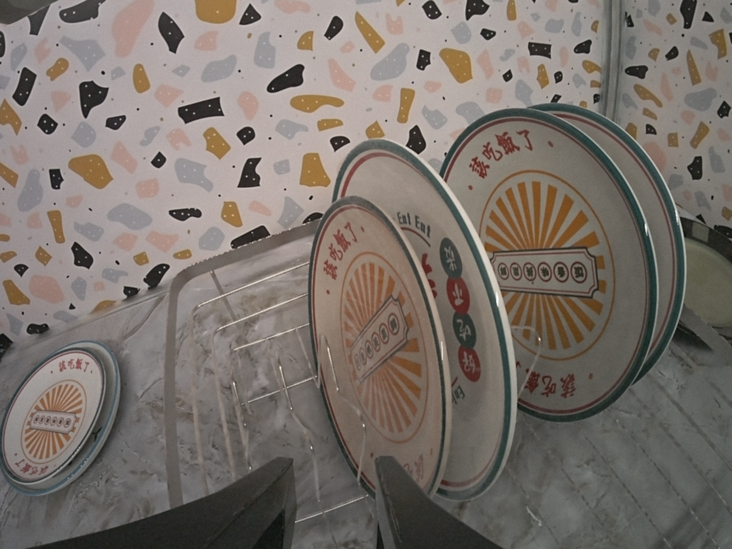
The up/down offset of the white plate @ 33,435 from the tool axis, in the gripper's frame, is 6 in down.
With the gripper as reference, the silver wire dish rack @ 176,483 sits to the left.
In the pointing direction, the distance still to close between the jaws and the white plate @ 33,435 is 6 in.
